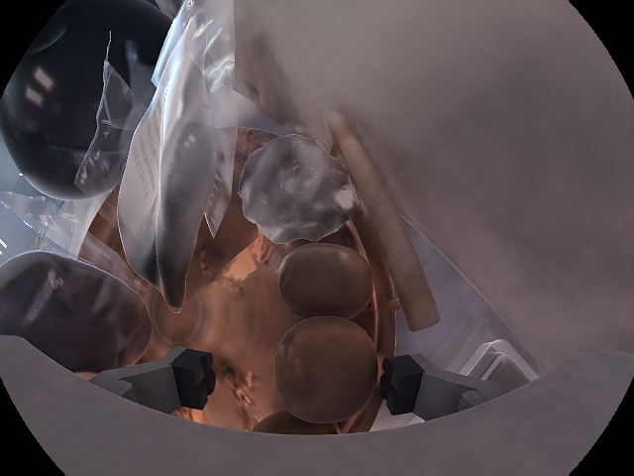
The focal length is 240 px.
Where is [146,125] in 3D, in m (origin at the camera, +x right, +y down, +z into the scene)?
(-0.093, -0.061, 0.096)

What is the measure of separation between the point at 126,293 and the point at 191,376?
3.52 inches

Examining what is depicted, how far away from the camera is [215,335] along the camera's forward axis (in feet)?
0.44

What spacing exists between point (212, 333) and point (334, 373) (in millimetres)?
95

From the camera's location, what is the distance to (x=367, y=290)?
102 mm

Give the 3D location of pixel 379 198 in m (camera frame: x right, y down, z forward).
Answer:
(0.024, -0.015, 0.087)

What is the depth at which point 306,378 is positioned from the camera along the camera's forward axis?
0.07m

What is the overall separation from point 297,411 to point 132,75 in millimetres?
235

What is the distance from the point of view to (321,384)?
2.91 inches

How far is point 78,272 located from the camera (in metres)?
0.08

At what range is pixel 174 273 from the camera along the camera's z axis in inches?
3.60

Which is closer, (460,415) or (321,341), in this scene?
(460,415)

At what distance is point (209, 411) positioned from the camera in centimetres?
11.6

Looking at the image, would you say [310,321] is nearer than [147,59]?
Yes

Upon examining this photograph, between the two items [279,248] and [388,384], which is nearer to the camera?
[388,384]

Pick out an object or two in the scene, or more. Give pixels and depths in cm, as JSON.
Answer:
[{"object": "clear plastic bag", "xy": [113, 152], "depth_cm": 9.8}, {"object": "kiwi", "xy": [329, 375], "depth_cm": 7.5}]

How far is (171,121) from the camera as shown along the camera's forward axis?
0.168 feet

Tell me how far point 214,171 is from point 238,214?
0.351ft
